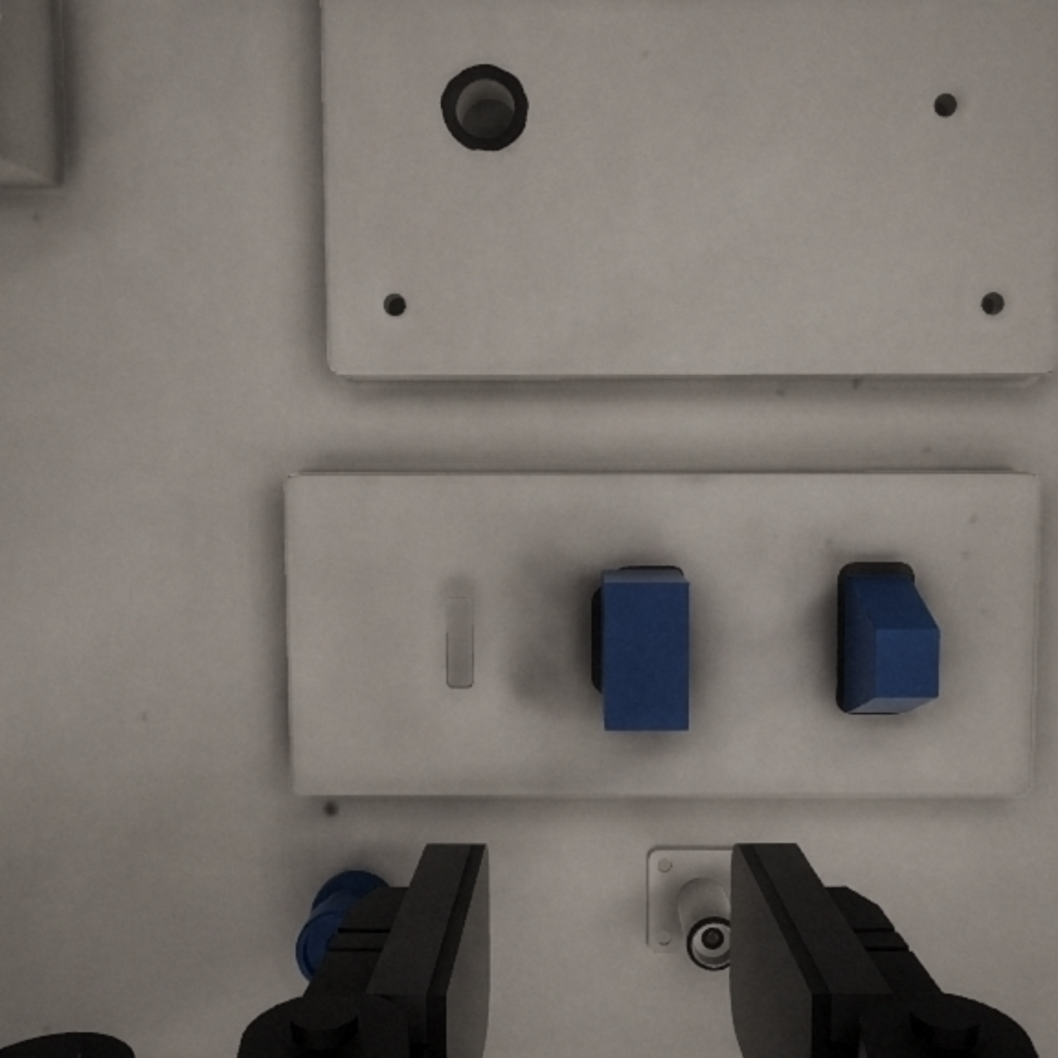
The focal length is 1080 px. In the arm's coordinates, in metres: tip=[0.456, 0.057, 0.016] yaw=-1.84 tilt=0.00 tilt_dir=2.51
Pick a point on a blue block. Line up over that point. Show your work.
Blue block: pixel (877, 638)
Going straight down, the gripper lands at: (597, 782)
Offset right in the image ≈ 0.039 m
Offset up in the image ≈ 0.029 m
Image right, in the arm's axes = (cos(yaw), sin(yaw)) = (cos(-1.84), sin(-1.84)) = (-0.266, -0.964)
Image up, in the arm's axes = (-sin(yaw), cos(yaw)) = (0.964, -0.266)
Move = offset right × image right + offset up × image up = 0.039 × (-0.266, -0.964) + 0.029 × (0.964, -0.266) = (0.018, -0.045) m
Goal = tip + move = (0.456, 0.057) + (0.018, -0.045) = (0.474, 0.012) m
Distance to move = √(0.018² + (-0.045)²) = 0.048 m
Lined up before moving (within 0.02 m)? 0.048 ≥ 0.02, so no
